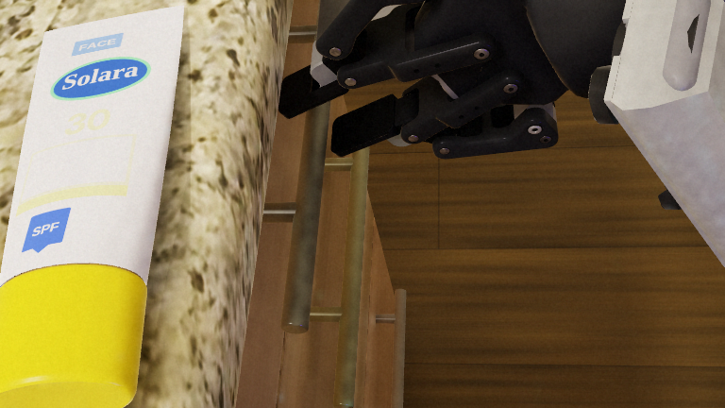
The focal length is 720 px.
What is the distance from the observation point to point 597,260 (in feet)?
3.657

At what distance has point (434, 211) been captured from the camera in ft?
3.930

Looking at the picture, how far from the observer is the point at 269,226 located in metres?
0.359

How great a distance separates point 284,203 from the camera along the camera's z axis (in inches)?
12.99

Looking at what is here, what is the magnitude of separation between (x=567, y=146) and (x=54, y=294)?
1122 millimetres

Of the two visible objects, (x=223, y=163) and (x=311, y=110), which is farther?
(x=311, y=110)

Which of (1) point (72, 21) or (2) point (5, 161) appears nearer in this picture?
(2) point (5, 161)

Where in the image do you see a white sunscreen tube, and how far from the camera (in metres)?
(58, 263), 0.204 metres

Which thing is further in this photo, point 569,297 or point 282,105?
point 569,297

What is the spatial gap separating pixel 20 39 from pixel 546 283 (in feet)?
3.063

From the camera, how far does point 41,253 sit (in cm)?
20.8

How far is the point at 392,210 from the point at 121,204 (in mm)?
996

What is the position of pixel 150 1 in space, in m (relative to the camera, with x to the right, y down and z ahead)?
(-0.088, -0.084, 0.299)

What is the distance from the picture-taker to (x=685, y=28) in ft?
0.579

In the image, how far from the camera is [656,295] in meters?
1.074

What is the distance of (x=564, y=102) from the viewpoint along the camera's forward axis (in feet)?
4.171

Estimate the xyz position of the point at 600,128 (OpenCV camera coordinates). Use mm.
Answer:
(410, -129, 1233)

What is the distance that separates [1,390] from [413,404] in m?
0.906
